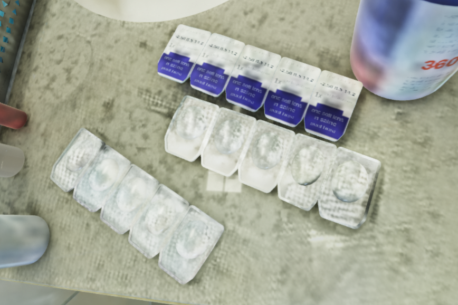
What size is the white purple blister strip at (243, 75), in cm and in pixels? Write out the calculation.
True size ≈ 14.5 cm
Endpoints: (165, 48), (351, 113)
Size in the image = √((351 - 165)² + (113 - 48)²) = 197 px
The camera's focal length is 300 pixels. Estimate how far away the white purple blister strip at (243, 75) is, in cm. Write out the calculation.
Distance = focal length × true size / size in the image = 300 × 14.5 / 197 = 22.1 cm
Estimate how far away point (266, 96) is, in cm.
20.7
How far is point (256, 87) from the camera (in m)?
0.208
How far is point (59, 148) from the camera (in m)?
0.249
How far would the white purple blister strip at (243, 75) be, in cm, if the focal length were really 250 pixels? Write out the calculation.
Distance = focal length × true size / size in the image = 250 × 14.5 / 197 = 18.4 cm
